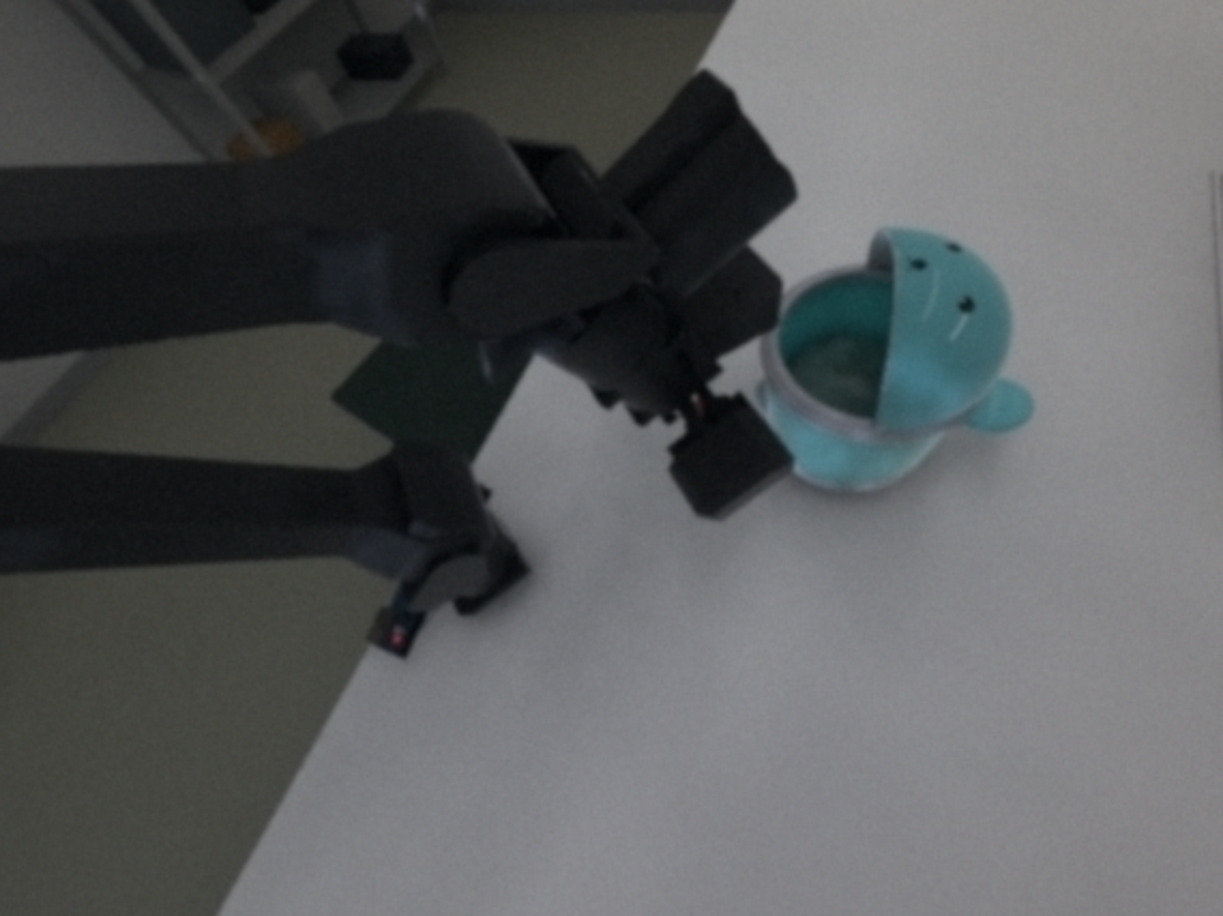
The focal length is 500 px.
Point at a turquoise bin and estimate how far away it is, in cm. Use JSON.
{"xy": [893, 350], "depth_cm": 27.6}
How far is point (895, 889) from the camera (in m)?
0.305
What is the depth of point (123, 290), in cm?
13.3
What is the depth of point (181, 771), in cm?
113.8
